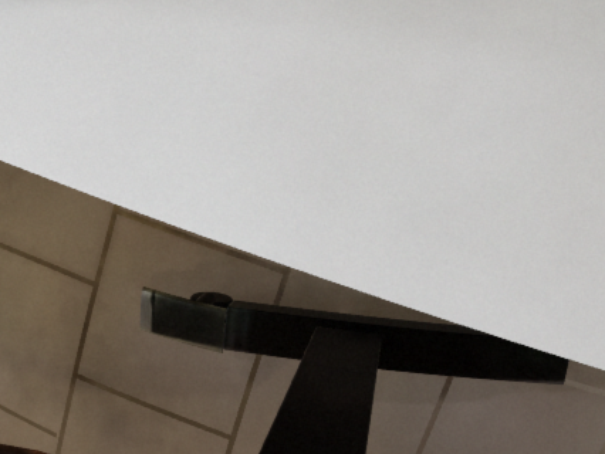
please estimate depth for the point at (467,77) 34.8 cm
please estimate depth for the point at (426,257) 36.5 cm
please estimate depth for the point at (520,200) 35.3 cm
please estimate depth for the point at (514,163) 35.1 cm
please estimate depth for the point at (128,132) 38.0 cm
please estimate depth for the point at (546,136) 34.6 cm
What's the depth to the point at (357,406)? 69.5 cm
